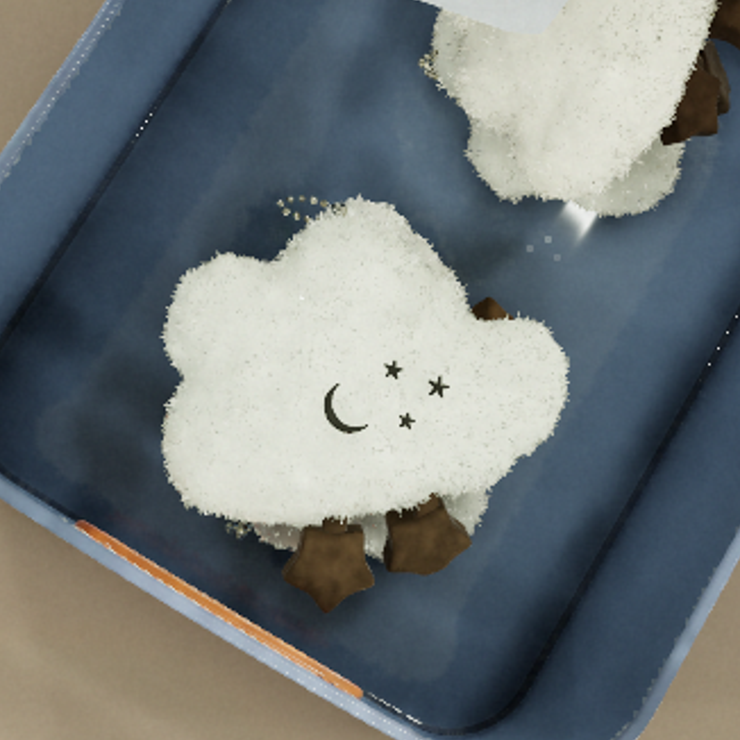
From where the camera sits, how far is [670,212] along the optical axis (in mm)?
458

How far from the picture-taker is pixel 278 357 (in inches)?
14.31

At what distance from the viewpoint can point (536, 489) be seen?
43.6 cm

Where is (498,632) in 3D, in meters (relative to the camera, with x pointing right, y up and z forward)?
(0.038, -0.077, 0.427)

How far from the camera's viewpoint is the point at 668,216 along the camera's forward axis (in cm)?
45.8

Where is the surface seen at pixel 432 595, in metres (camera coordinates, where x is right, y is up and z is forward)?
(0.018, -0.066, 0.424)

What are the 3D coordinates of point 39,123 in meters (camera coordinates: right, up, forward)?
(-0.077, 0.056, 0.347)

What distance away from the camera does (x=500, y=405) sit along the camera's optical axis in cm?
37.3

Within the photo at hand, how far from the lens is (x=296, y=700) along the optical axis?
0.423 metres

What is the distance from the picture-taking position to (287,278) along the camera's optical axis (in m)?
0.374

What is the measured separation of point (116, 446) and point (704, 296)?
7.27 inches

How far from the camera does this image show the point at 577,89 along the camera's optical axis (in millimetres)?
389

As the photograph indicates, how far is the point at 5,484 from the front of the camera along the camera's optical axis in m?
0.329
